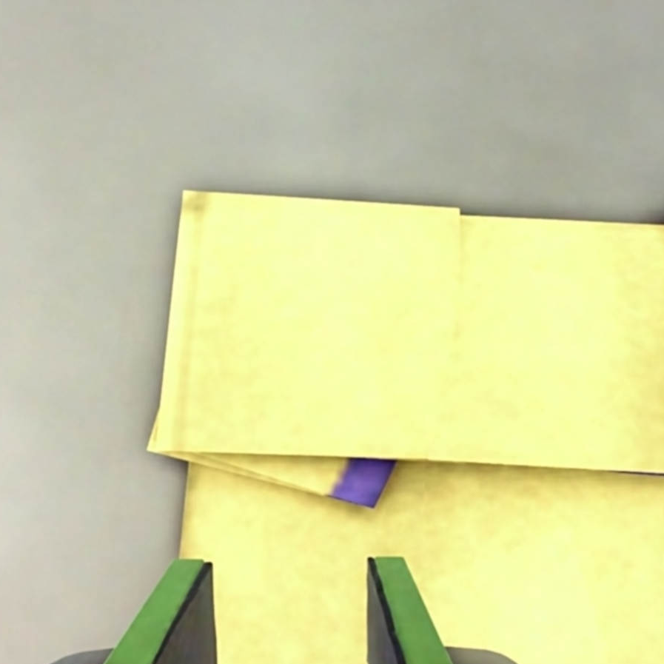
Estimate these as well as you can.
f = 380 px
Guess how far the spot at [280, 508] is from the lens. In cm, please. Leave out the unit.
12.7
What's the camera depth reading for the spot at [482, 166] in cm? Leave out the unit.
15.2
Please tell me the depth of the spot at [548, 252] as seen from the camera. In cm, please. Leave out the unit.
13.4
Which one is closer up, the spot at [411, 194] or the spot at [438, 306]?
spot at [438, 306]
